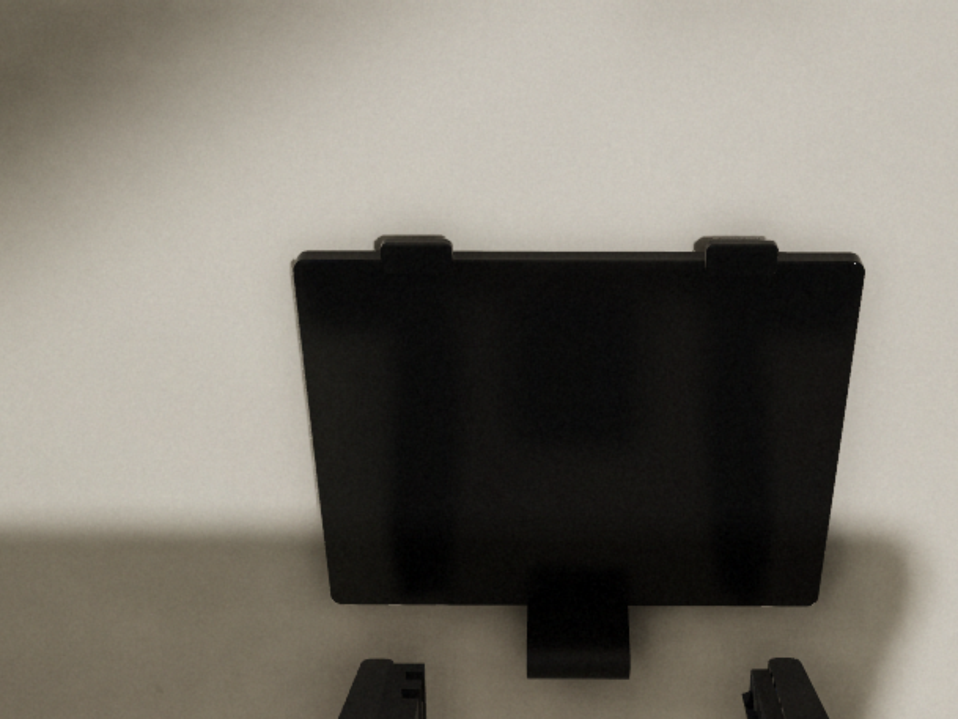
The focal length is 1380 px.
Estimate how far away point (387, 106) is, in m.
0.14
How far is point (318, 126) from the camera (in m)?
0.14
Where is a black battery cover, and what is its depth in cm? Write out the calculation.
Pixel: (700, 460)
Edges: (314, 459), (838, 459)
Apparent size = 838 - 314 = 524 px
Physical size ≈ 6.0 cm
Depth = focal length * physical size / apparent size = 1380 * 6.0 / 524 = 15.8 cm
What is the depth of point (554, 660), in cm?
16.3
